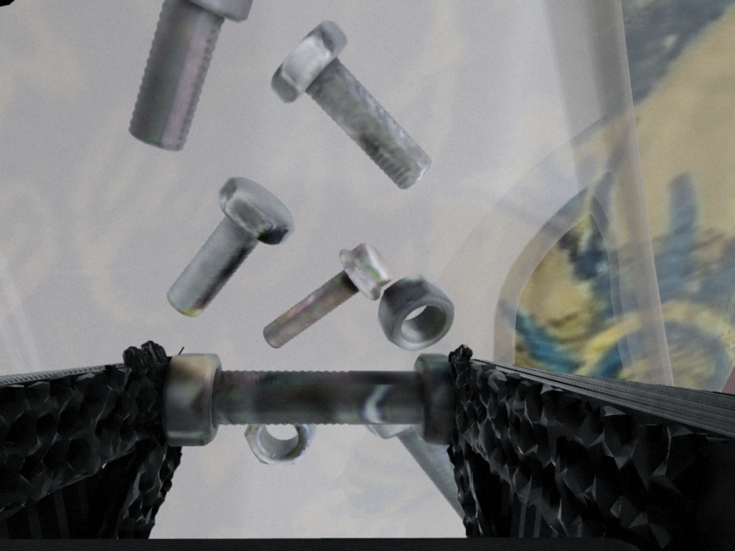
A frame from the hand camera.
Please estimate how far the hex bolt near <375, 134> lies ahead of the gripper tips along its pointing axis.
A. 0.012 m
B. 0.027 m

B.

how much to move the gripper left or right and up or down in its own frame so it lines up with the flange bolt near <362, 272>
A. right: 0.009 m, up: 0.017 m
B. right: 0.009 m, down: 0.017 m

A.

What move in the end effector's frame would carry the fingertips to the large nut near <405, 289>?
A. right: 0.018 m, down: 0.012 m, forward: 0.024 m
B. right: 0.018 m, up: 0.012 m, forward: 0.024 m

B.

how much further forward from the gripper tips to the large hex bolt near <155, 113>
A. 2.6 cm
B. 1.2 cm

A.

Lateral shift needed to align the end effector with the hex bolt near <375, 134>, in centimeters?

Right: 1.1 cm

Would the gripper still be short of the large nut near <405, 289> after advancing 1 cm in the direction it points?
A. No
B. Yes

B.

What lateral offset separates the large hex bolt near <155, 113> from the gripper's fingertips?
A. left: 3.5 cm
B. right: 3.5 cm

A.

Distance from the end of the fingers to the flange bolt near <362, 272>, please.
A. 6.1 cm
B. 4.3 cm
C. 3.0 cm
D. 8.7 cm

C.

